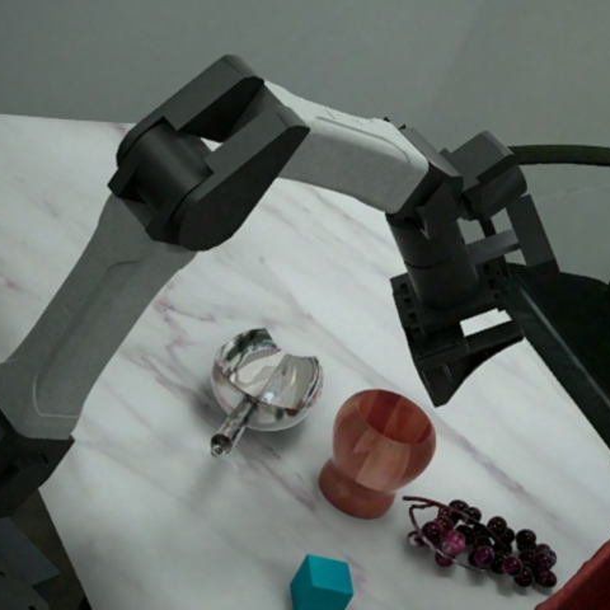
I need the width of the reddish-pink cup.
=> 0.09 meters
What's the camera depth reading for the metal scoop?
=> 1.88 meters
